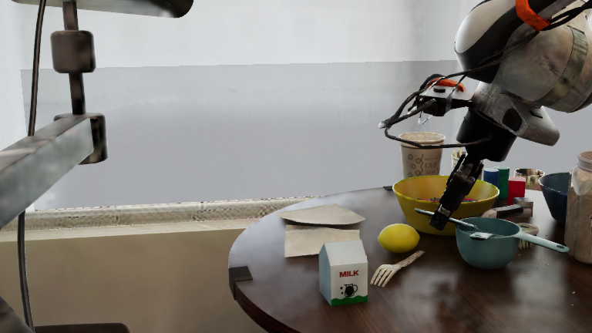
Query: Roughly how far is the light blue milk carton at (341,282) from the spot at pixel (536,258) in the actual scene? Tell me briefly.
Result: ~0.34 metres
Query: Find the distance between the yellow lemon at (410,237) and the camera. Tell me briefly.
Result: 1.04 metres, roughly.
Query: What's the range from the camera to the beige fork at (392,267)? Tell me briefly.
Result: It's about 0.96 metres away.
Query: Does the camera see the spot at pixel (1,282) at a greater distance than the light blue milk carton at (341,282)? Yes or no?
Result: yes
